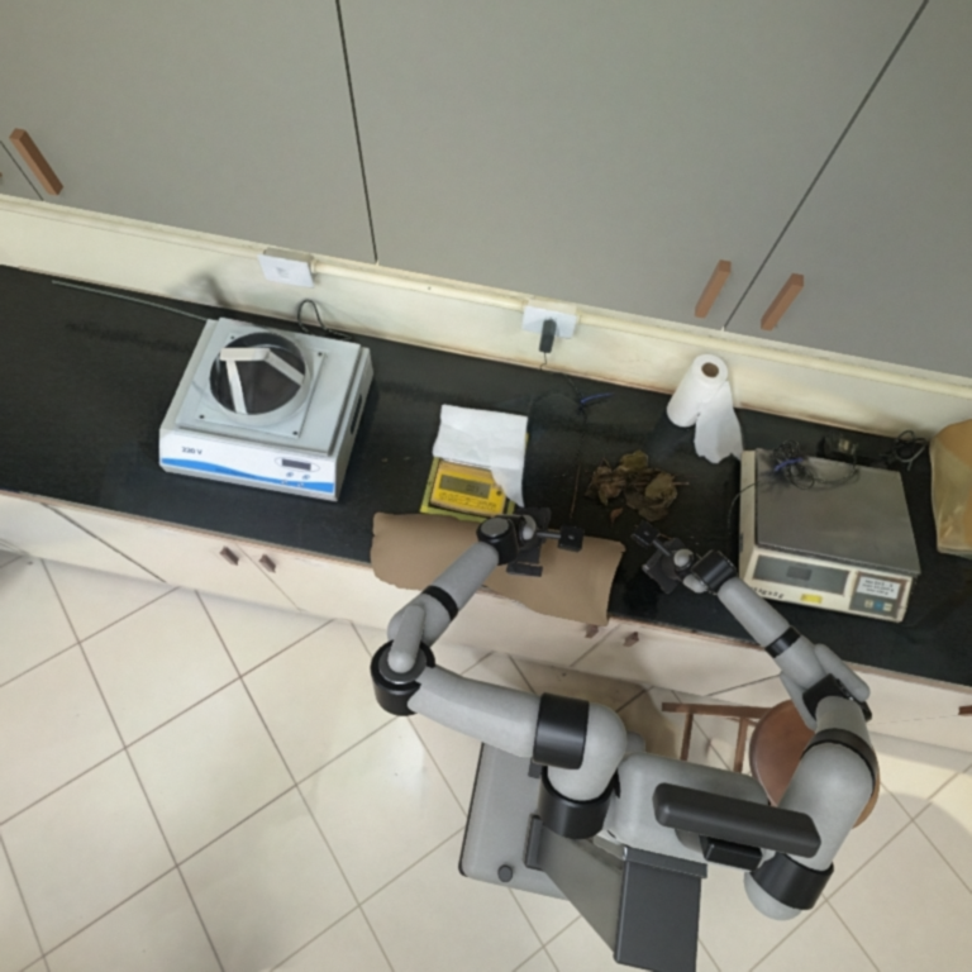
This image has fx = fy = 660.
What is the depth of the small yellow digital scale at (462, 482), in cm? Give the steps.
Actual size ≈ 16.2 cm
Edge pixels: (435, 481), (505, 495)
Apparent size = √((505 − 435)² + (495 − 481)²) = 71 px
Depth = focal length × actual size / apparent size = 660 × 16.2 / 71 = 150.6 cm
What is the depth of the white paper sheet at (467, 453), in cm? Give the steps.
Actual size ≈ 20.5 cm
Edge pixels: (432, 448), (523, 461)
Apparent size = √((523 − 432)² + (461 − 448)²) = 92 px
Depth = focal length × actual size / apparent size = 660 × 20.5 / 92 = 147.1 cm
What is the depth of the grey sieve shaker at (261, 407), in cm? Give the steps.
Actual size ≈ 40.2 cm
Edge pixels: (176, 391), (358, 426)
Apparent size = √((358 − 176)² + (426 − 391)²) = 185 px
Depth = focal length × actual size / apparent size = 660 × 40.2 / 185 = 143.4 cm
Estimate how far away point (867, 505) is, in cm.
145.2
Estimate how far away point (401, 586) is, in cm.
142.8
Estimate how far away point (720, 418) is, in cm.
159.2
